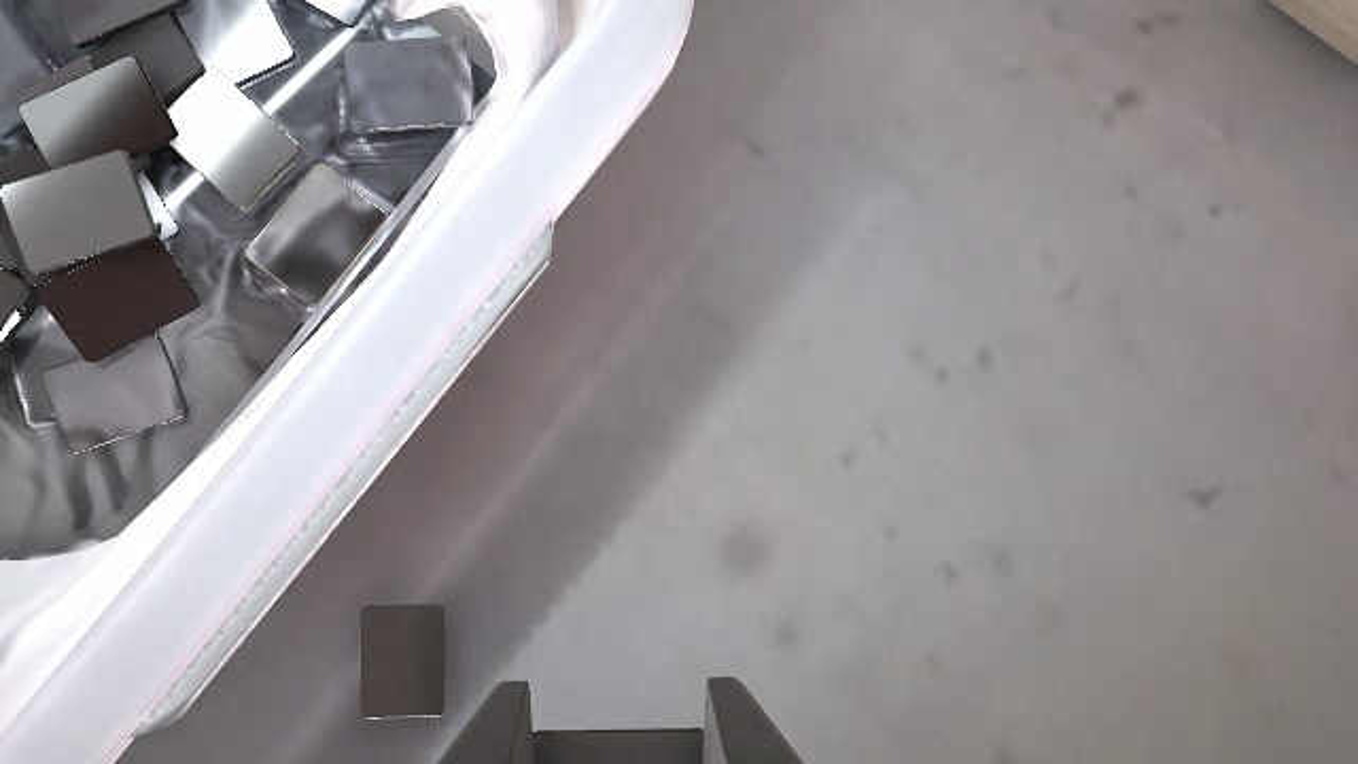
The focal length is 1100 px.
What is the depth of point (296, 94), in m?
0.170
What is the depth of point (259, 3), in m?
0.169
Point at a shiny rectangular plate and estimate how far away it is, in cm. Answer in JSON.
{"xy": [289, 253], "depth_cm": 16.8}
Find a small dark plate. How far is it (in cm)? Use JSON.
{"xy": [399, 667], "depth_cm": 18.1}
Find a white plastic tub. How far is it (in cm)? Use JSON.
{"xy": [204, 616], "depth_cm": 12.1}
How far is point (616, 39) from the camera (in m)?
0.125
